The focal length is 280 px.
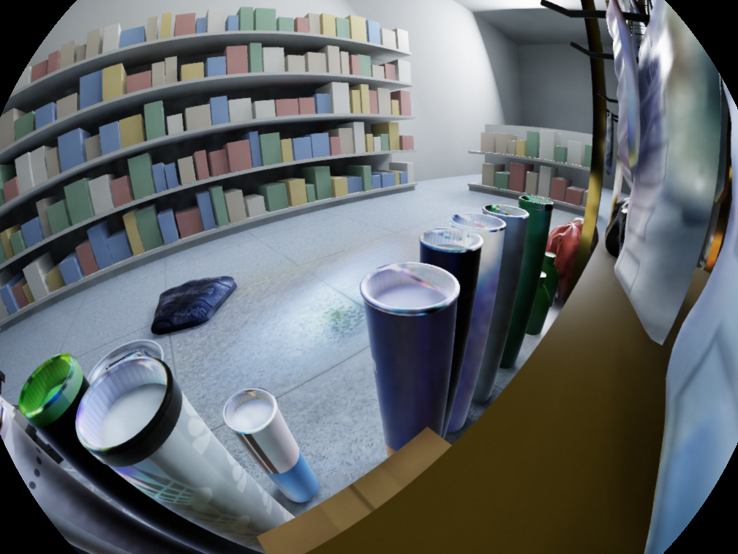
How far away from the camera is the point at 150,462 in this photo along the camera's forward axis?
0.078 metres

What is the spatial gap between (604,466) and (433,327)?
0.465 feet

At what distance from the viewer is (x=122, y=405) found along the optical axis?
106 millimetres

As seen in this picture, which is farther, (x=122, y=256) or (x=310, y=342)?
(x=122, y=256)

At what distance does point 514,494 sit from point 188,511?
7.20 inches

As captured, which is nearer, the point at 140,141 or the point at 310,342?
the point at 310,342

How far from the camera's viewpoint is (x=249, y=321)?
834 millimetres

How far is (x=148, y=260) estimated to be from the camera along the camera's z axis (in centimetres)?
141.2

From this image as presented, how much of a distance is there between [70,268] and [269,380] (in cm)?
172.1

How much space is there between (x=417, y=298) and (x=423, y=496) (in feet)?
0.449

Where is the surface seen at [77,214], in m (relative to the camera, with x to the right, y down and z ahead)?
(-1.760, -0.372, 0.983)

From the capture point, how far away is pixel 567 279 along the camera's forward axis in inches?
30.77

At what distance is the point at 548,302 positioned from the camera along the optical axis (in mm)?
630

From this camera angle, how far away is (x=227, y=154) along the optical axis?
1542 mm

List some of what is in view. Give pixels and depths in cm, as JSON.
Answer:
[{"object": "short shuttlecock tube", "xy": [289, 466], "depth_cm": 29.7}]

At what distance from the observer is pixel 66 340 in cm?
68.3

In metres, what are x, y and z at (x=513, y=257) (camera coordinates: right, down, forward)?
(0.205, -0.028, 0.358)

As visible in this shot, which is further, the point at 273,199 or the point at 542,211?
the point at 273,199
